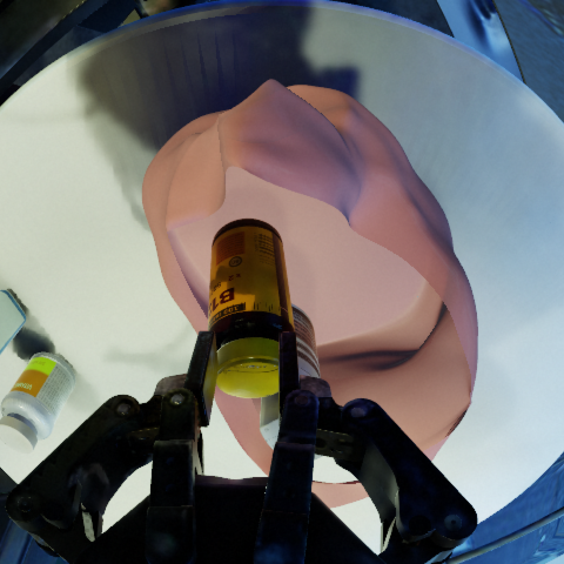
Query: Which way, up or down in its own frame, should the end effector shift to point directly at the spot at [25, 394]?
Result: You'd move down.
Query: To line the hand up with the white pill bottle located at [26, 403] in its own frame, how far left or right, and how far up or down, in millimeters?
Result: You'd move 199 millimeters left and 115 millimeters down.
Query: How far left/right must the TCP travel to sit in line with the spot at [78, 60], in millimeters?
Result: Looks like 120 millimeters left.
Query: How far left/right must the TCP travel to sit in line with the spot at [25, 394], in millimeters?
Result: Looks like 205 millimeters left.
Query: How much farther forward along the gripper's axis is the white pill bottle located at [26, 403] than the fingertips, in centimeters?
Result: Around 5.4 centimeters forward.
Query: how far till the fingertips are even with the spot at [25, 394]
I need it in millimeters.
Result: Something like 63 millimeters.
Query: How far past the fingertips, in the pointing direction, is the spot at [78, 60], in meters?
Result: 0.121 meters or so.
